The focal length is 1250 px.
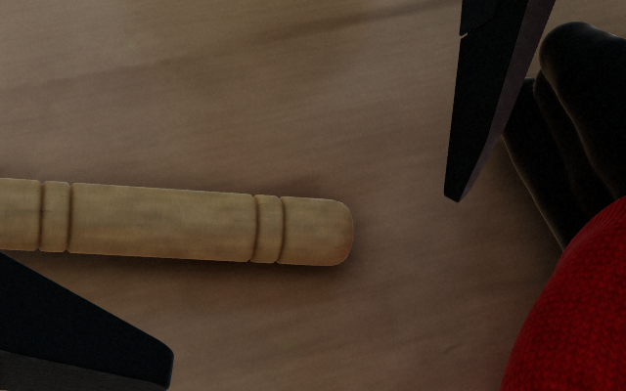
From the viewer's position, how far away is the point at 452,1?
0.375m

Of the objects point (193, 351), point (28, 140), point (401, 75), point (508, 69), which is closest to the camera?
point (508, 69)

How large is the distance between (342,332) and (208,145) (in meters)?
0.064

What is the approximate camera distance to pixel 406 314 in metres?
0.310

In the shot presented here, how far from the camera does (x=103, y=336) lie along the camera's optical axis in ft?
0.339

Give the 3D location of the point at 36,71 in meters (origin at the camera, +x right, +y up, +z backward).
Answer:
(-0.074, 0.033, -0.336)

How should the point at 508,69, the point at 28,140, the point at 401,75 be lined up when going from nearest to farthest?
the point at 508,69 → the point at 28,140 → the point at 401,75

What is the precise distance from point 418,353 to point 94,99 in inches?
4.31

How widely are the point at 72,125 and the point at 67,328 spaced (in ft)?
0.759

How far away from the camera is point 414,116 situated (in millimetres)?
347

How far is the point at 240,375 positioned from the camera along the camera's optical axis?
0.964 ft

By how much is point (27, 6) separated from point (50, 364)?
262mm

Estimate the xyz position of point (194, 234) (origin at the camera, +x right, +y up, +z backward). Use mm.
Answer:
(-28, -9, -294)

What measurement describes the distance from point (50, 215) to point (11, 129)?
1.88 inches

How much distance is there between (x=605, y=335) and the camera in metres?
0.250

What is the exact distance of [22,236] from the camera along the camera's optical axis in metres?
0.285

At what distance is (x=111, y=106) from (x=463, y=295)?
10.5 centimetres

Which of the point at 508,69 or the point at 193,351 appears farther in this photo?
the point at 193,351

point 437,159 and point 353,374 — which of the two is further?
point 437,159

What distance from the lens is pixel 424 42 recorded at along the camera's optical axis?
0.364 meters

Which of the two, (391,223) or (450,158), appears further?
(391,223)

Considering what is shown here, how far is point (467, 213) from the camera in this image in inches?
13.03

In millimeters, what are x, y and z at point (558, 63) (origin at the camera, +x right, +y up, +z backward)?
(59, 32, -302)
